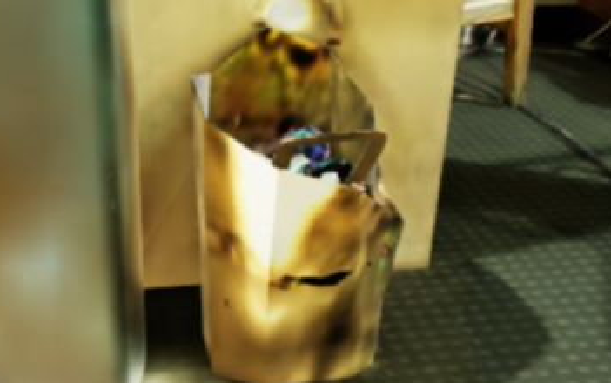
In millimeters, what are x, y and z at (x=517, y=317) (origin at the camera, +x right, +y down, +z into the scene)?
(292, 174, 1213)

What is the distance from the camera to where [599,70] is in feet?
7.485

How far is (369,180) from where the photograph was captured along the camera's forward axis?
1.134 m

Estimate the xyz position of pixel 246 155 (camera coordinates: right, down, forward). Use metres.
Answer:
(-0.059, -0.035, 0.858)

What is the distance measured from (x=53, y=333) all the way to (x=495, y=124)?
122.1 centimetres

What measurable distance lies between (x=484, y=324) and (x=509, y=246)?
0.787 ft

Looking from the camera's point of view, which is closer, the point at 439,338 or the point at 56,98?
the point at 56,98

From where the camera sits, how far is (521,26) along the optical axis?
190.2 cm

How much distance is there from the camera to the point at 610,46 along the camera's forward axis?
2.497 metres

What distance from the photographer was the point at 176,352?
43.17 inches

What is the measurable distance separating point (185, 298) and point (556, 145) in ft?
3.048

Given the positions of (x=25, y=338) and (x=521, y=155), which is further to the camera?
(x=521, y=155)

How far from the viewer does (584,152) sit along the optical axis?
5.785ft

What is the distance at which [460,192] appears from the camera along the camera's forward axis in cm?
157.3

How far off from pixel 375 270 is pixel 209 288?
0.628 ft

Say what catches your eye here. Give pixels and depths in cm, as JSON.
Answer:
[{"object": "paper bag", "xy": [326, 267], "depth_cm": 94.1}]

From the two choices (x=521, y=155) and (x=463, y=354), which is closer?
(x=463, y=354)

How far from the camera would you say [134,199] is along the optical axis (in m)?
0.944
